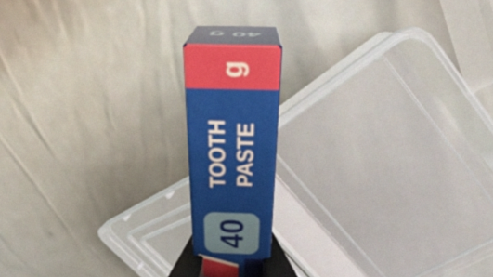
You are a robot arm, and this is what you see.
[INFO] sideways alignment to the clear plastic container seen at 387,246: right 8.9cm
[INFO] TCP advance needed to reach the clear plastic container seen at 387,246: 5.3cm
